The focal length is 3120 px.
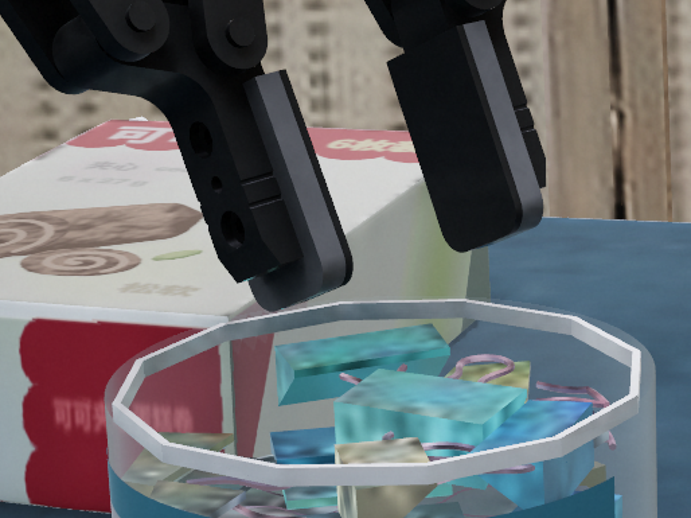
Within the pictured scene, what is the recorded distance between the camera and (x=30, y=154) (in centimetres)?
147.4

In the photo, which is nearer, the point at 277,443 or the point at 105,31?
the point at 105,31

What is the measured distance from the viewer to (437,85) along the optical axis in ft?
1.824

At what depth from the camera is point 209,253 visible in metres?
0.675

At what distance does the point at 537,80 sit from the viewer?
4.393 feet

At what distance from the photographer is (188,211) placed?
0.709m

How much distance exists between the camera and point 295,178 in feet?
1.710

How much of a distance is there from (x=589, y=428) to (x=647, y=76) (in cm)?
78.8

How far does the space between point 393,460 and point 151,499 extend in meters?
0.042

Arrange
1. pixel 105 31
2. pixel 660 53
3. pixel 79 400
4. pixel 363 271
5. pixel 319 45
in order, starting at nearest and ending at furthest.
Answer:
1. pixel 105 31
2. pixel 79 400
3. pixel 363 271
4. pixel 660 53
5. pixel 319 45

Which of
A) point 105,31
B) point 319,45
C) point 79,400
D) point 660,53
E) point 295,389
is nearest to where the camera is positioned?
point 105,31

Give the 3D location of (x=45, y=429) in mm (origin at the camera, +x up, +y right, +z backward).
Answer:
(-36, -63, -653)

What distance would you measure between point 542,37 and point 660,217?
0.092 meters

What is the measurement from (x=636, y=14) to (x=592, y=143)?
63 mm

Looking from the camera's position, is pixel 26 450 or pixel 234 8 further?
pixel 26 450

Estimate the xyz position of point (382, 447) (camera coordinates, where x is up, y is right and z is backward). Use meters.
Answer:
(-0.032, 0.006, -0.532)

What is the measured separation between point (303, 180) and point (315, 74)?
87.0 centimetres

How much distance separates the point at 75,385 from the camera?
2.125 feet

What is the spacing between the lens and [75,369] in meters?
0.647

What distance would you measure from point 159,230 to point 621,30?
640 millimetres

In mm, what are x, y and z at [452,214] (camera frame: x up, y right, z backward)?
(8, 19, -560)

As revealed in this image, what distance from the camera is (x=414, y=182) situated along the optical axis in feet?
2.374
